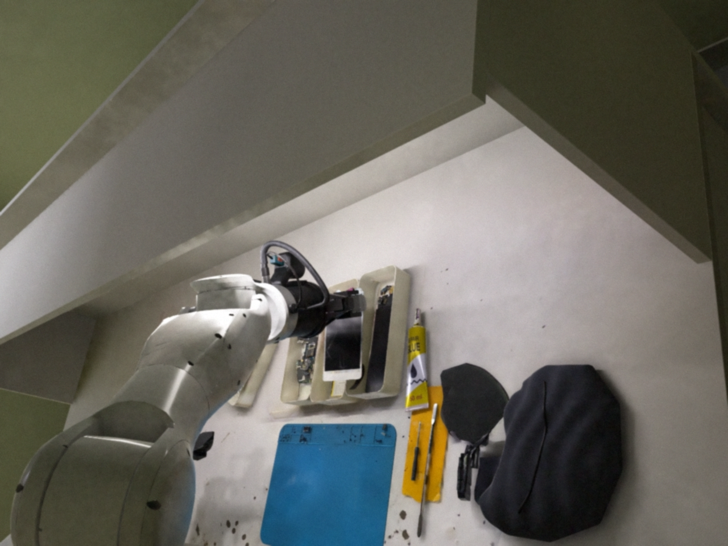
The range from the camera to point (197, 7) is 83.6 centimetres.
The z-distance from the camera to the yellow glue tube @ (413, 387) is 94.1 centimetres.
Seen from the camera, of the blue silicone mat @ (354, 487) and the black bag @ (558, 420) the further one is the blue silicone mat.
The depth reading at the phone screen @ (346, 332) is 99.4 centimetres.
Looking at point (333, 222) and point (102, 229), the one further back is point (333, 222).
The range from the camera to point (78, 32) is 186.0 centimetres.
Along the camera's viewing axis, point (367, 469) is 97.2 centimetres out.
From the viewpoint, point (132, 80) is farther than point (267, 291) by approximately 15.7 centimetres.
